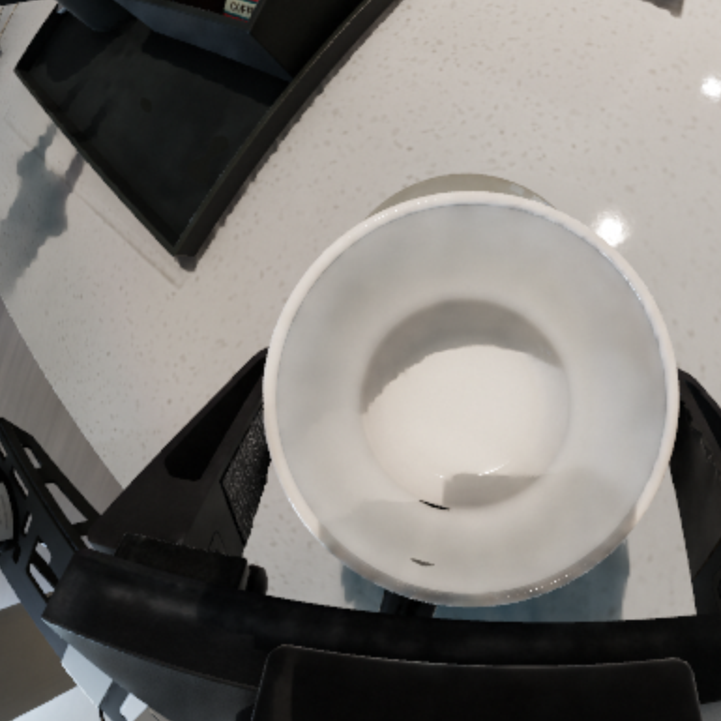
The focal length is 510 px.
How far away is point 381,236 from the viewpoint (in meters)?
0.112

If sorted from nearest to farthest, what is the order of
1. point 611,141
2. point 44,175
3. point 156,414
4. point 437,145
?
1. point 611,141
2. point 437,145
3. point 156,414
4. point 44,175

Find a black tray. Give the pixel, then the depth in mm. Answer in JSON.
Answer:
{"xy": [143, 105], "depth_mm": 295}

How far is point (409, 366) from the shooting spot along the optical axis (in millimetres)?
185

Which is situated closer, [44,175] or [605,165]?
[605,165]

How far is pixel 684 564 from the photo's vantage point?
176 mm

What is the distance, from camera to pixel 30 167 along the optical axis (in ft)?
1.166

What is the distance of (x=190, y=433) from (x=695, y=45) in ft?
0.872

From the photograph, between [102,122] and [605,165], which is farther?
[102,122]

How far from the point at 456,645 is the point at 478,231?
9.7cm

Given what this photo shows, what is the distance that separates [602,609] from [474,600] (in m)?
0.141

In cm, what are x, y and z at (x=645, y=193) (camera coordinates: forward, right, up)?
(18.7, 12.1, 7.2)

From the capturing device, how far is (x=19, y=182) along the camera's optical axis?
361mm

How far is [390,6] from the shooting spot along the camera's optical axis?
0.773ft

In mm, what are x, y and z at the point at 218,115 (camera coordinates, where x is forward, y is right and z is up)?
(268, -88, 141)

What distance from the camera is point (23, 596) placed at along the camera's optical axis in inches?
16.47

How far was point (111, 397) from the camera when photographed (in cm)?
29.8

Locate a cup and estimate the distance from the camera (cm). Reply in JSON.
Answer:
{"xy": [508, 422], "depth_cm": 17.7}

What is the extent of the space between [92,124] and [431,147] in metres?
0.263
